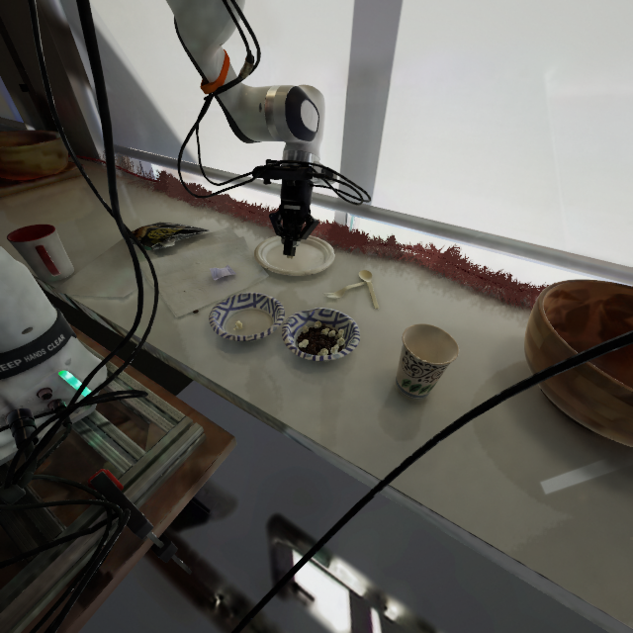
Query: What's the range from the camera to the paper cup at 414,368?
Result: 17.9 inches
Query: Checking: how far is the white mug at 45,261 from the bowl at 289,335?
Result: 22.5 inches
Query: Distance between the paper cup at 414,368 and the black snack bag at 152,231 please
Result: 31.9 inches
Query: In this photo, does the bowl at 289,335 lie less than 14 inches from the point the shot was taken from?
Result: no
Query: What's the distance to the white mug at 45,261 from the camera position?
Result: 26.0 inches
